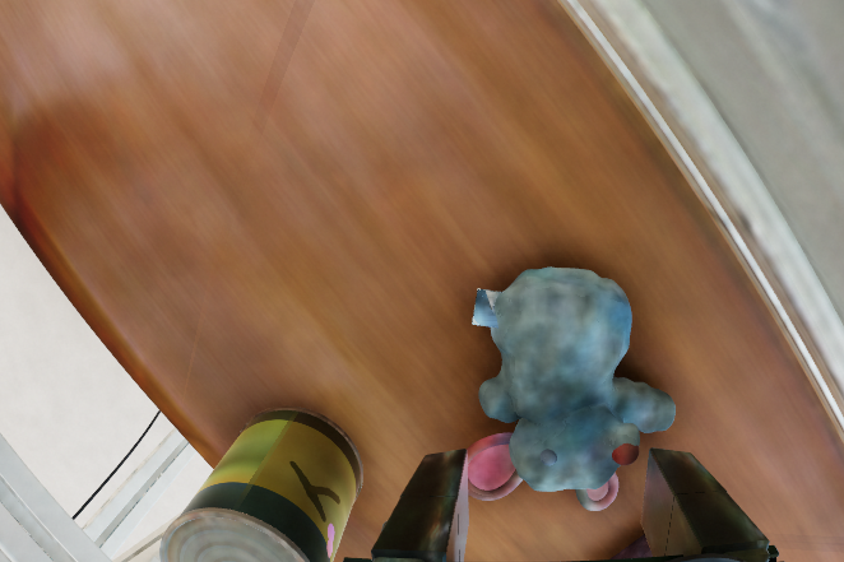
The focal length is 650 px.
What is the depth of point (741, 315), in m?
0.181
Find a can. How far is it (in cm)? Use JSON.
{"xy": [267, 534], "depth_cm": 13.3}
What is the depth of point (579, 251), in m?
0.176
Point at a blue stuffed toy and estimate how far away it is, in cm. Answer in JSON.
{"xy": [555, 365], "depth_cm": 15.7}
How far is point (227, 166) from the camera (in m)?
0.171
